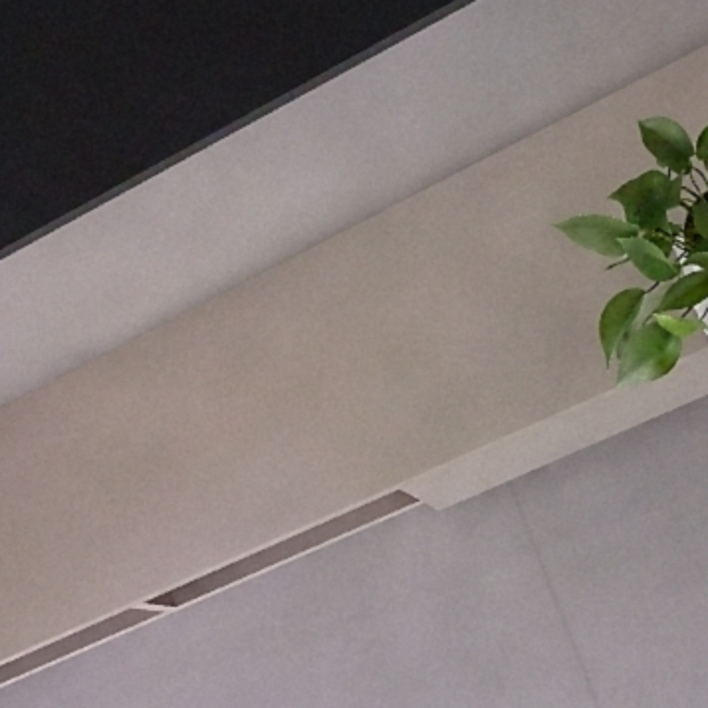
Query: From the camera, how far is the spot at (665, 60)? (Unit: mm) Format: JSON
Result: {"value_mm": 1122}
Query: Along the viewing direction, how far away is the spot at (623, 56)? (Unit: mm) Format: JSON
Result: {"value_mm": 1093}
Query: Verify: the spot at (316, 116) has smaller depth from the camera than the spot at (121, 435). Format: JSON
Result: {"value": true}
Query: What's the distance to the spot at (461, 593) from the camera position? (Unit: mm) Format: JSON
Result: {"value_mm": 1307}
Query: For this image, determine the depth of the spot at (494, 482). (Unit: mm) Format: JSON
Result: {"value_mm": 1233}
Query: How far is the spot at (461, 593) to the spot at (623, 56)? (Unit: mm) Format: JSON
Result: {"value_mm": 729}
